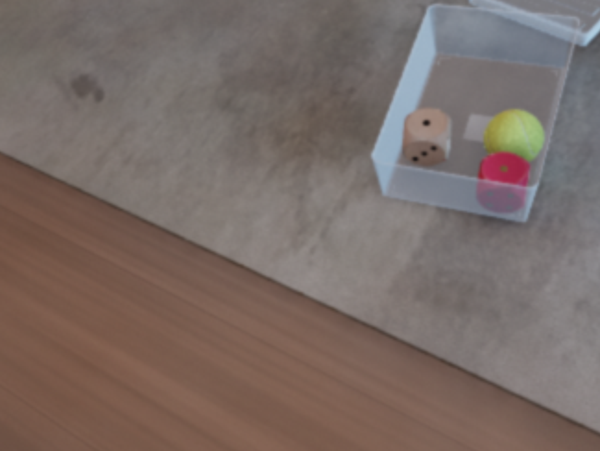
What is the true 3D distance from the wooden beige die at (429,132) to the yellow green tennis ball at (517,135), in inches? 3.7 in
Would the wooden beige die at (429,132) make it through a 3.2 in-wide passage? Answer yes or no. yes
